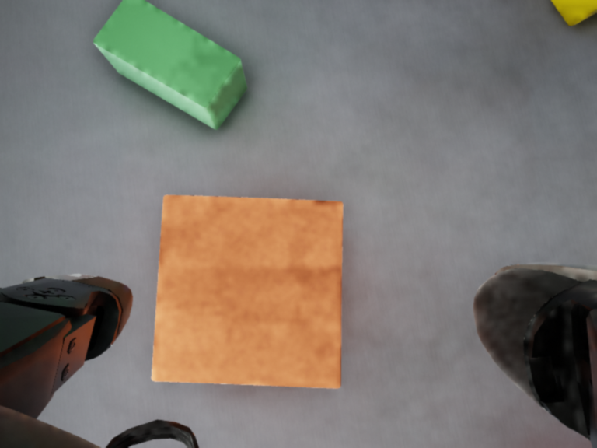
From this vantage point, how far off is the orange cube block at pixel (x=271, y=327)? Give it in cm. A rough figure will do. 13 cm
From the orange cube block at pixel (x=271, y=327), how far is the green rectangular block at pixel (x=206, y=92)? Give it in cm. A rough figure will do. 10 cm
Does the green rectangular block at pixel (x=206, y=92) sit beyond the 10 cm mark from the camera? yes
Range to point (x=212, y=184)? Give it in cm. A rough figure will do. 20 cm
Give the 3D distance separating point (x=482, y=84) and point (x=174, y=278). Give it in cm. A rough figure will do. 17 cm
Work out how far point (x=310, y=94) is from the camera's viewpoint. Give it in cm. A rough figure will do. 21 cm
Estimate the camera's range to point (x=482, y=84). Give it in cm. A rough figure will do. 21 cm
